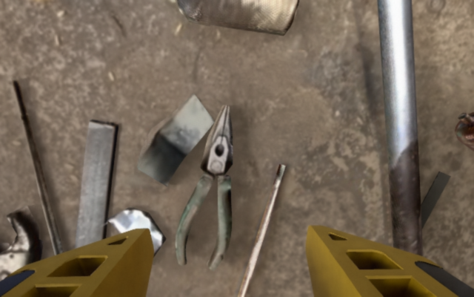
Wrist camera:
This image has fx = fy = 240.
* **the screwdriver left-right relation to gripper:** right
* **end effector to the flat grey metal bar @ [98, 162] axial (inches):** 5.6
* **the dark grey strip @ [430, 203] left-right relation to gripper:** right
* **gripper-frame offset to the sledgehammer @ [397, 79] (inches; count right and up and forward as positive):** (+5.6, +1.2, +5.6)
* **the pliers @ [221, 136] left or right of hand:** left
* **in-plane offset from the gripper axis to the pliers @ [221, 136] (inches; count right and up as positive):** (-0.4, -0.8)
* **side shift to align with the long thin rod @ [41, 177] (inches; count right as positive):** -7.5
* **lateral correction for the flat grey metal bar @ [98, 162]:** left
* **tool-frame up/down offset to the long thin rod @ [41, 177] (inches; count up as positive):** -2.4
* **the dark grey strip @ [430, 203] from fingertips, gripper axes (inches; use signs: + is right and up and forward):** (+8.1, -3.6, +5.0)
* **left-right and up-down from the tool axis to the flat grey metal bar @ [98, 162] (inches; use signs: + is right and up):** (-5.3, -1.9)
